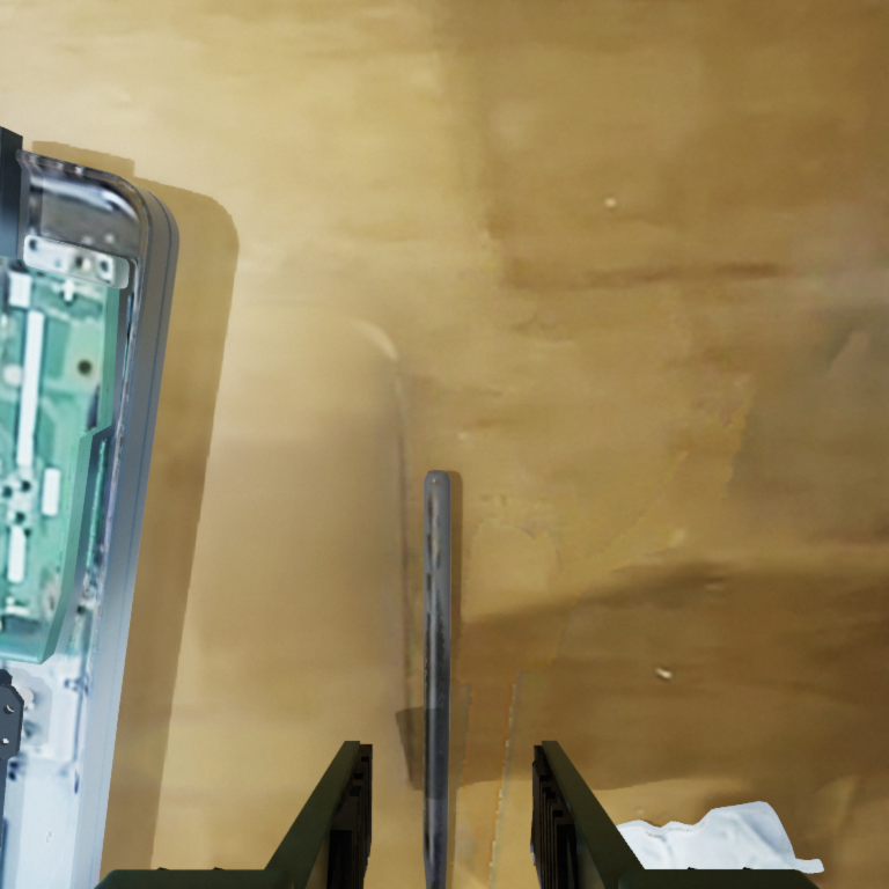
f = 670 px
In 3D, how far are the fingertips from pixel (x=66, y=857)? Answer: 10.2 cm.
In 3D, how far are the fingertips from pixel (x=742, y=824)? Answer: 8.7 cm.
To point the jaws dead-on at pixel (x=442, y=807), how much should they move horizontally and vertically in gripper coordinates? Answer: Left: 0.2 cm / down: 1.2 cm.
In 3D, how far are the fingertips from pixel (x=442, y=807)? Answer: 2.2 cm.
